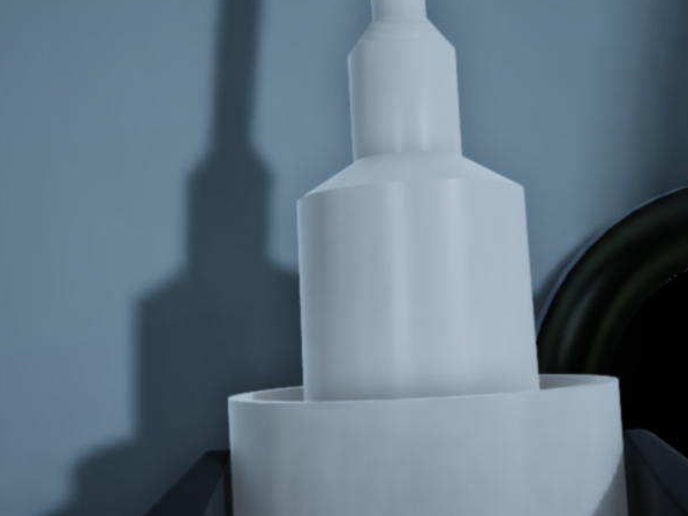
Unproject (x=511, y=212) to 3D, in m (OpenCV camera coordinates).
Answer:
(0.017, -0.005, 0.108)

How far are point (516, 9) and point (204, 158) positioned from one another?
0.166 ft

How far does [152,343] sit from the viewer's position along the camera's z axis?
0.146m

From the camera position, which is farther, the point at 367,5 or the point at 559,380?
the point at 367,5

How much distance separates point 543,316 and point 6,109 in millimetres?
80

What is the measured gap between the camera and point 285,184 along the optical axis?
151mm

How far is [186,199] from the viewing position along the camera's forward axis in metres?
0.147

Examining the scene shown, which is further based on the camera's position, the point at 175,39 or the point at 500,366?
the point at 175,39

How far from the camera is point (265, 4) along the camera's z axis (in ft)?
0.483

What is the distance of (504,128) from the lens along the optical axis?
0.155m

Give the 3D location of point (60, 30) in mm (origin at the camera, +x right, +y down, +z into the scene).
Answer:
(-37, -30, 138)

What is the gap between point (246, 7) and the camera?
147 mm

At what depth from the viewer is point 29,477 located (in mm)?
138

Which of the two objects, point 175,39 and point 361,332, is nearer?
point 361,332

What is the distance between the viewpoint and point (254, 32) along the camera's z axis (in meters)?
0.147

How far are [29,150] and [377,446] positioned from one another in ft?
0.230

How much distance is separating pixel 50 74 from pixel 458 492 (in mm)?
81

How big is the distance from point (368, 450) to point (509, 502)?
14 millimetres

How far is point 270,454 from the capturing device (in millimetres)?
100

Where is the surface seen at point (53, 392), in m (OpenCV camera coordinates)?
(-0.039, 0.018, 0.140)
